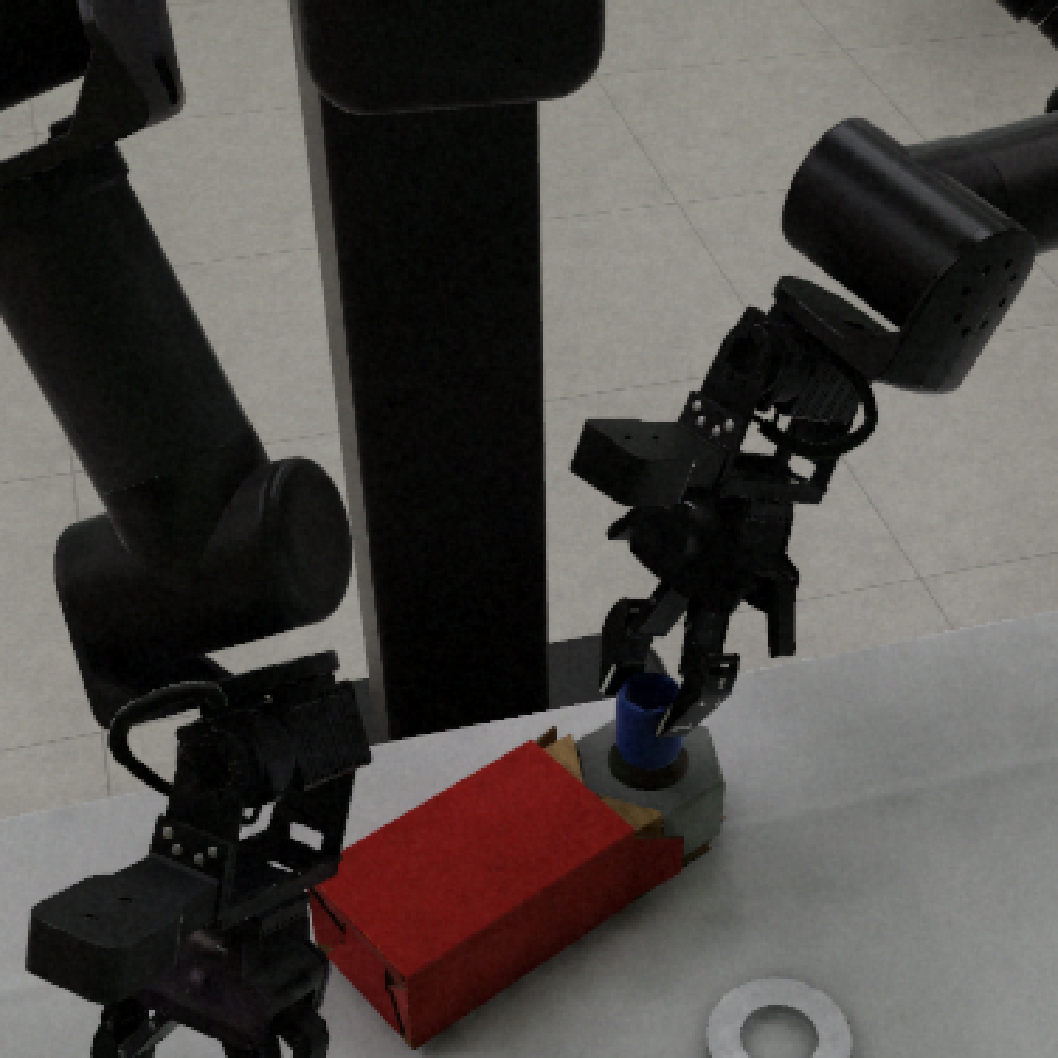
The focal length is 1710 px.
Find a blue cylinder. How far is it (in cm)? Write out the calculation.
Pixel: (631, 735)
Edge pixels: (649, 673), (649, 770)
Apparent size = 770 - 673 = 97 px
Physical size ≈ 5.8 cm
Distance = focal length * physical size / apparent size = 1710 * 5.8 / 97 = 102.2 cm
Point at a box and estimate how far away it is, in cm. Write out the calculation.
Pixel: (502, 831)
Edge pixels: (343, 974), (602, 801)
Apparent size = sqrt((602 - 343)^2 + (974 - 801)^2) = 311 px
Physical size ≈ 17.8 cm
Distance = focal length * physical size / apparent size = 1710 * 17.8 / 311 = 97.9 cm
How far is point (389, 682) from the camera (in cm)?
159.6
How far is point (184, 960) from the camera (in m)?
0.799
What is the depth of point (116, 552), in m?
0.774
